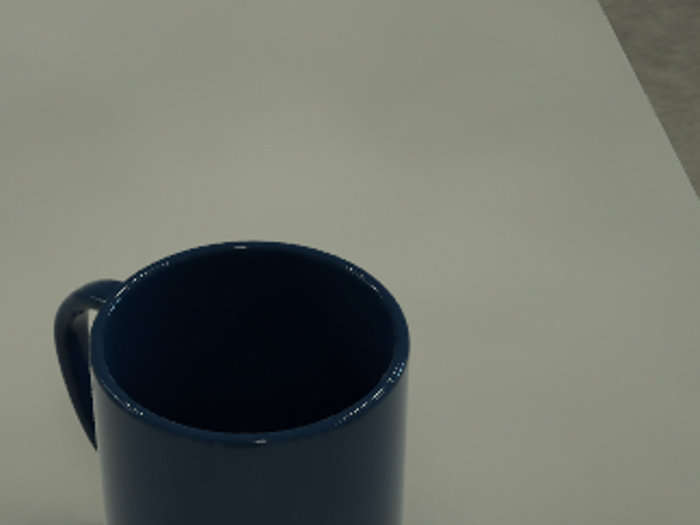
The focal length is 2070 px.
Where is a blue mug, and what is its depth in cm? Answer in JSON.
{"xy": [249, 370], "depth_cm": 56.9}
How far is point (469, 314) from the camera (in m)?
0.667
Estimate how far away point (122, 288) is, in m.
0.531
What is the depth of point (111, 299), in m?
0.528
